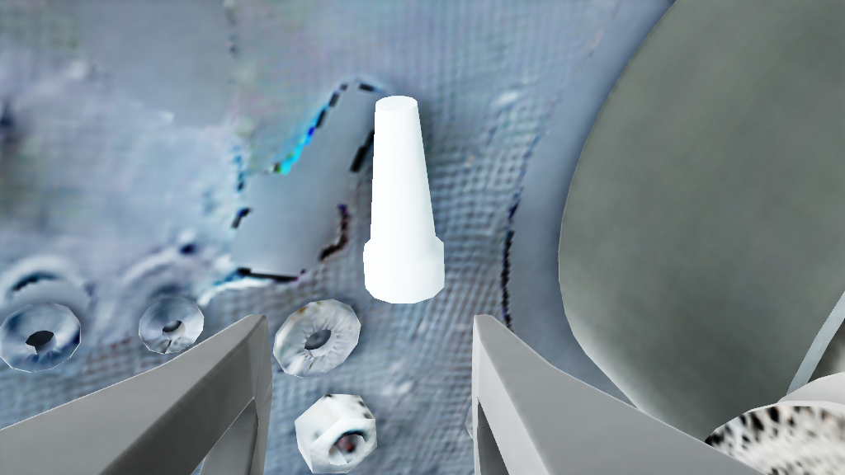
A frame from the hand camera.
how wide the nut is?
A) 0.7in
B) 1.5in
A
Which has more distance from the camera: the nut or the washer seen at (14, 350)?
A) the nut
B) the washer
A
